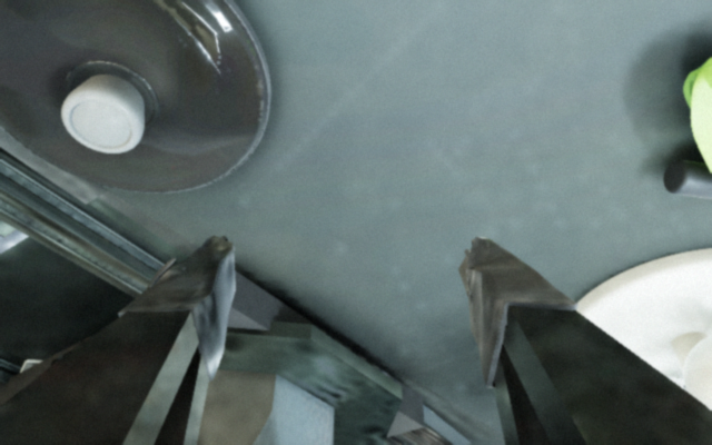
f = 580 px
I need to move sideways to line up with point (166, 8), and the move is 6.0 cm to the left.
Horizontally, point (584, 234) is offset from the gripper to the right.
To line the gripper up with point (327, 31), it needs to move 0.9 cm to the left.
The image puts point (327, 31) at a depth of 21.1 cm.
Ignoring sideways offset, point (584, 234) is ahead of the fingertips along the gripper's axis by 11.5 cm.
